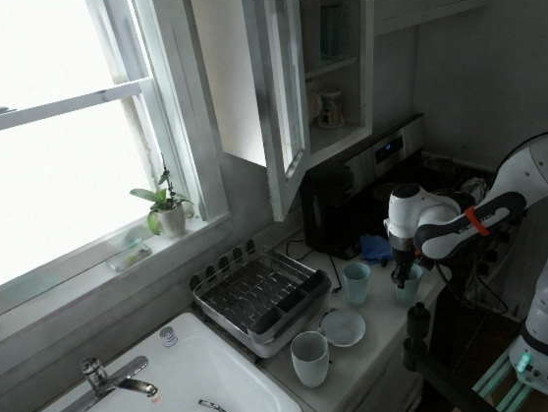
* **distance from the white cup seen at (316, 357) to the cutlery caddy seen at (318, 279):** 0.24 m
* **camera depth of the dish rack seen at (303, 321):** 1.11 m
* **depth reading for the potted orchid seen at (158, 219):** 1.20 m
* **depth reading for point (477, 184):** 1.52 m
* **shallower of the cutlery caddy seen at (318, 279) and point (484, 233):** Point (484, 233)
